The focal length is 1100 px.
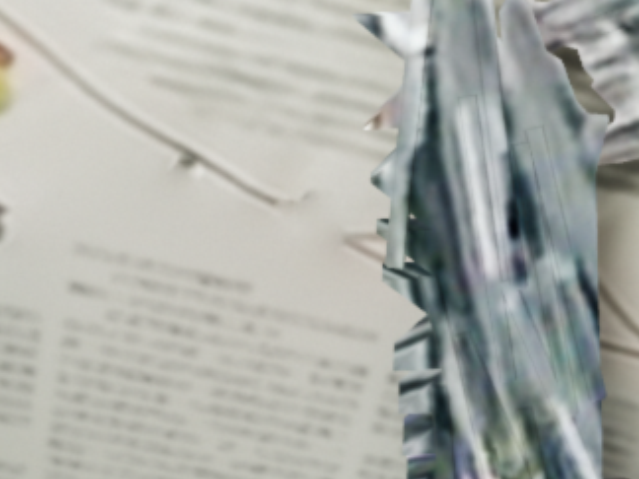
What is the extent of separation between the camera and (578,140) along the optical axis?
0.146 m

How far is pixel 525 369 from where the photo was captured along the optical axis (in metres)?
0.157

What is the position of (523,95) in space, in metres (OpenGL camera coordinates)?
(0.027, 0.019, -0.143)

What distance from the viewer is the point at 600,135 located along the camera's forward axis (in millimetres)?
145

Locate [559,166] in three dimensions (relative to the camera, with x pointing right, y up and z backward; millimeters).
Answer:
(33, 10, -147)

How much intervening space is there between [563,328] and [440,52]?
4.4cm

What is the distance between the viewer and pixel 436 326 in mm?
155

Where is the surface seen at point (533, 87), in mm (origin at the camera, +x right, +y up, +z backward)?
(28, 20, -143)

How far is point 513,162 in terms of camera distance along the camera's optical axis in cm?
14.7

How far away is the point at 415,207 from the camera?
0.492 feet

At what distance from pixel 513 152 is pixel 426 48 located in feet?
0.060

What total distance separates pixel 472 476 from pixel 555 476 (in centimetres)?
1.3

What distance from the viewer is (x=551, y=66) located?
5.57 inches

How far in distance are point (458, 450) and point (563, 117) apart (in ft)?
0.172

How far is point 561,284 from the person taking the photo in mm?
153

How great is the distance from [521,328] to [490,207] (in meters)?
0.019

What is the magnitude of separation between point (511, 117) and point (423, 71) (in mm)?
13

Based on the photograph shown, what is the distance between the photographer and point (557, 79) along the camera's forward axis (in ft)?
0.466
